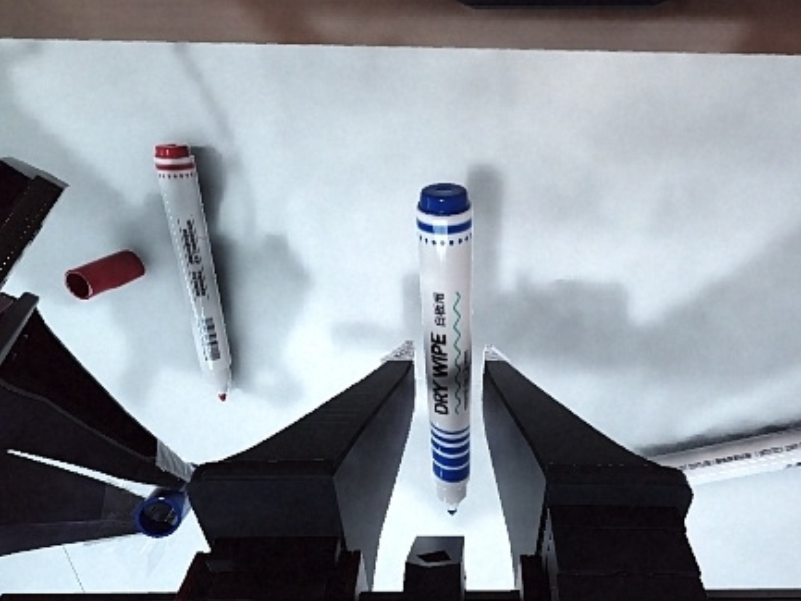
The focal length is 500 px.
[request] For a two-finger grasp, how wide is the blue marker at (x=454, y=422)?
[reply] 15 millimeters
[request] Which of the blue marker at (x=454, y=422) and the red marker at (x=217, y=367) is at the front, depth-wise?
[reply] the blue marker
